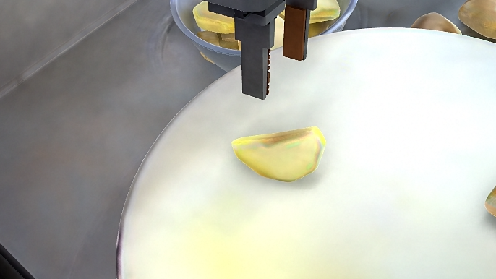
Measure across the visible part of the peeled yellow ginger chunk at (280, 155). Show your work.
True size ≈ 3.6 cm
Edge pixels: (277, 133), (284, 182)
Apparent size = √((284 − 277)² + (182 − 133)²) = 49 px
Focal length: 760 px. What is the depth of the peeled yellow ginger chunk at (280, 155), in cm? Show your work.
Distance = focal length × true size / apparent size = 760 × 3.6 / 49 = 55.8 cm
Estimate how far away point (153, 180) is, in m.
0.556
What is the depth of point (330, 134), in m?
0.565
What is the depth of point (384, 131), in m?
0.561
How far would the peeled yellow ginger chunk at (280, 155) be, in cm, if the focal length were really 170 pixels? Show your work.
Distance = focal length × true size / apparent size = 170 × 3.6 / 49 = 12.5 cm
